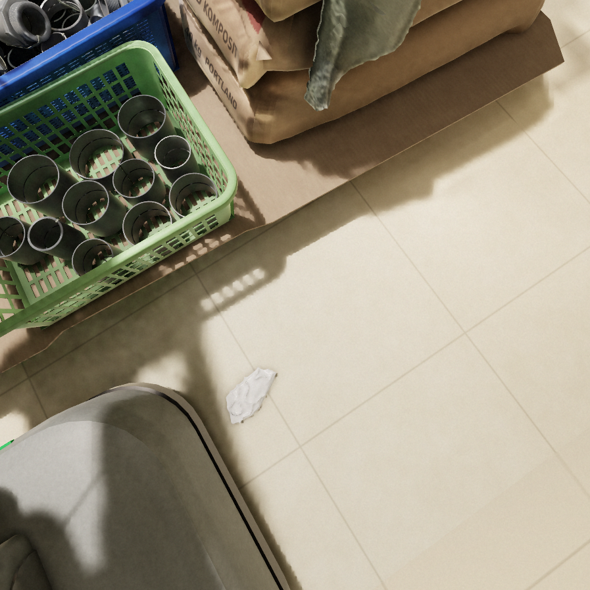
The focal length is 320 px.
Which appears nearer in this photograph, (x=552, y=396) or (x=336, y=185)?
(x=336, y=185)

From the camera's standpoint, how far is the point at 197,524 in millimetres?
454

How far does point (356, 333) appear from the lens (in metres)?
0.736

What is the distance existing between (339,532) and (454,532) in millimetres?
224

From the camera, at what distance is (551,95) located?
2.768 feet

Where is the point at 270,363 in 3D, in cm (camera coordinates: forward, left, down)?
(71.0, 6.5, 14.4)

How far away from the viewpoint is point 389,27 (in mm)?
373

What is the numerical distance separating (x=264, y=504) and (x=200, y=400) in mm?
240

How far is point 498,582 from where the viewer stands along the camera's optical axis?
28.31 inches

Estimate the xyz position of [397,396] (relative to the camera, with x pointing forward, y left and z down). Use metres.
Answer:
(0.732, -0.206, 0.207)

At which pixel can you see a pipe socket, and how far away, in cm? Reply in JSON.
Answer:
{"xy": [157, 191], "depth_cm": 53.1}

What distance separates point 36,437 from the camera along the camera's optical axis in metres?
0.430

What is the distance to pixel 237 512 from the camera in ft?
1.913

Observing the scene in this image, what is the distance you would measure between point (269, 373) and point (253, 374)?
3.4 cm

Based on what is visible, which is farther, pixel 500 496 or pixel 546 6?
pixel 546 6

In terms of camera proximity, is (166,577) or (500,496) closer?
(166,577)

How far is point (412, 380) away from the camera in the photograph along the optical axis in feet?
2.423

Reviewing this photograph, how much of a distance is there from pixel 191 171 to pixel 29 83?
27.6 centimetres
